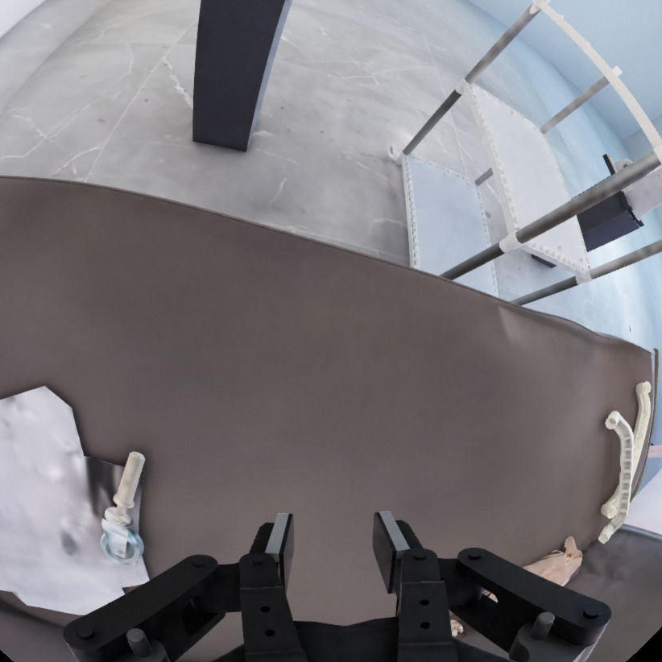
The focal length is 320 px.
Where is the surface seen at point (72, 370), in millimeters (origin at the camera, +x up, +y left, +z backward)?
(-38, 227, -216)

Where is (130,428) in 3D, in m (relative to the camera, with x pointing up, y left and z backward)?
(-0.086, 0.172, -0.230)

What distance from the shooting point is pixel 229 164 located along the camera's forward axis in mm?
658

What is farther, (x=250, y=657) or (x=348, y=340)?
(x=348, y=340)

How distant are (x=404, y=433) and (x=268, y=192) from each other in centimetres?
60.1

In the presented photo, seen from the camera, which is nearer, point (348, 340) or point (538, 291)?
point (348, 340)

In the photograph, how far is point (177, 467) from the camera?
240mm

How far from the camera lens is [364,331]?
0.313 meters

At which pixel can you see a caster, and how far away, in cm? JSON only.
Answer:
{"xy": [117, 536], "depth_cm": 18.7}

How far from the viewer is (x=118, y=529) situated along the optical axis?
7.45 inches

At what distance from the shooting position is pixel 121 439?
0.226 m

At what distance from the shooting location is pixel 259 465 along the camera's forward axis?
265mm

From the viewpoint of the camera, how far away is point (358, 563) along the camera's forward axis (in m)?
0.285

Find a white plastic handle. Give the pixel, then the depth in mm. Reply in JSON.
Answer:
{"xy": [605, 535], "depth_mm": 410}

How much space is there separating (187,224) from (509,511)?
1.781 feet

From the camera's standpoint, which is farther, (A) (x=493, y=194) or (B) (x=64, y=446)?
(A) (x=493, y=194)

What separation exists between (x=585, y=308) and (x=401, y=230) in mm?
1002

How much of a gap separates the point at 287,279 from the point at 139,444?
0.203 meters

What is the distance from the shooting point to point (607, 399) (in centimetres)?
48.0
